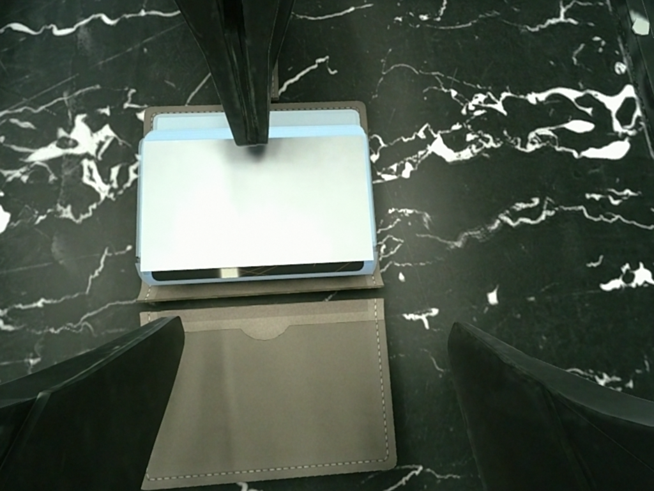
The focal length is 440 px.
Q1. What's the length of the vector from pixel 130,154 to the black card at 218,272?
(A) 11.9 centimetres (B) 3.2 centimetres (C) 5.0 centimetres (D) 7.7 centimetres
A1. D

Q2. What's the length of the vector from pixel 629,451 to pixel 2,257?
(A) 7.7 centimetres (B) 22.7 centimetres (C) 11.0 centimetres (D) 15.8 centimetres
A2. B

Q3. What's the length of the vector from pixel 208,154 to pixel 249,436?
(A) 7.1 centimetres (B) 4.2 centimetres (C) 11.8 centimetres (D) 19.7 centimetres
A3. C

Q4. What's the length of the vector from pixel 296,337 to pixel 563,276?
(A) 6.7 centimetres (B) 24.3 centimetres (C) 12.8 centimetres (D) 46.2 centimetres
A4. C

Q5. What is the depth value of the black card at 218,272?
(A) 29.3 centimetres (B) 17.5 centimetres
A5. B

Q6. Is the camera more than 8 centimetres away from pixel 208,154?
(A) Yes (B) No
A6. A

